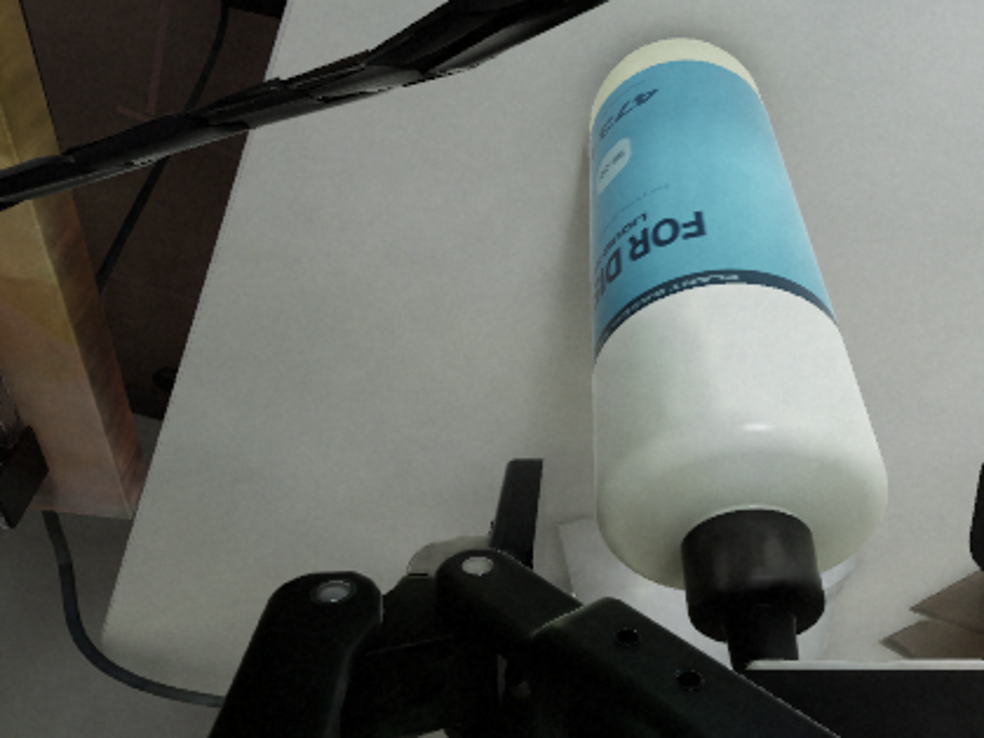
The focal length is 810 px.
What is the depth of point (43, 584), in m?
1.163
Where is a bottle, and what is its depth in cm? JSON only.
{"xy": [705, 196], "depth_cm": 19.9}
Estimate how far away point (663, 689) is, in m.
0.081
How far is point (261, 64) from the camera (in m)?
1.046
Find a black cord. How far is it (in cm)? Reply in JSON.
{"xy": [142, 203], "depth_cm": 69.8}
